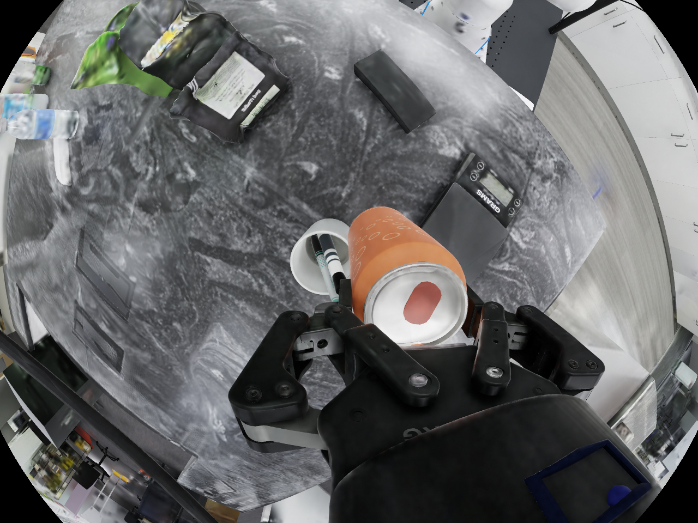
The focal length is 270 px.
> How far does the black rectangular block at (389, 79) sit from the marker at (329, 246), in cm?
24.7
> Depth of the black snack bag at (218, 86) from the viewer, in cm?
25.5
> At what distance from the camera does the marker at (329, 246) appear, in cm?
35.0
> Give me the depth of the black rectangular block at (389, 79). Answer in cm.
30.2
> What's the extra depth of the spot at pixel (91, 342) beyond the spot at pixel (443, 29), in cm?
14.3
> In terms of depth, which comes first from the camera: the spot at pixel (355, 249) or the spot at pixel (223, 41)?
spot at pixel (355, 249)
